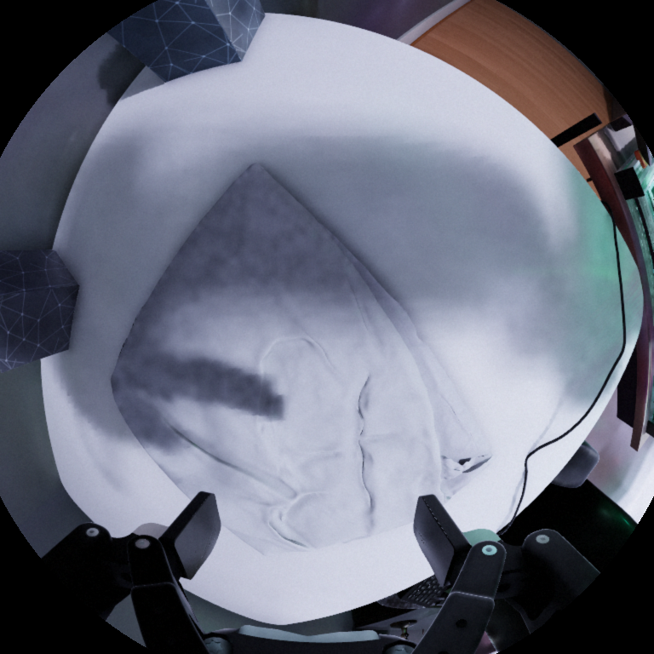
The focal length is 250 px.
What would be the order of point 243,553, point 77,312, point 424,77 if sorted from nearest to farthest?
point 424,77
point 77,312
point 243,553

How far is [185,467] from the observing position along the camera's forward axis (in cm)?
21.0

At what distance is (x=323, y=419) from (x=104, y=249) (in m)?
0.294

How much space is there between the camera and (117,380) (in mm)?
202

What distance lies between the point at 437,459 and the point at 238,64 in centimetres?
42.9

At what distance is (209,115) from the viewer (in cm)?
16.6

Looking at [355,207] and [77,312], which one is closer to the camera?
[355,207]

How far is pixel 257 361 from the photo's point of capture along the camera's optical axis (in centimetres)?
17.6

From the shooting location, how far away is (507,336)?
18.1 cm

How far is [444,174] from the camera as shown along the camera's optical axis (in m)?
0.163

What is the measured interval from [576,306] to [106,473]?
713 mm

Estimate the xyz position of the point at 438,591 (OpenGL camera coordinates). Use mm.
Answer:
(303, -716, -366)

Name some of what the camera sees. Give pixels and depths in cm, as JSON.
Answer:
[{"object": "folded cloth", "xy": [263, 414], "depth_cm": 18.6}]

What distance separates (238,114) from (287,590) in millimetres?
705

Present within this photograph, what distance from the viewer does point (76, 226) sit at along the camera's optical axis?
19.7 cm

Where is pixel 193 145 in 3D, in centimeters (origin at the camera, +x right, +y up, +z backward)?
(-12.6, 17.1, -17.3)

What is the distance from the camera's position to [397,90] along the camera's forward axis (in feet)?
0.491
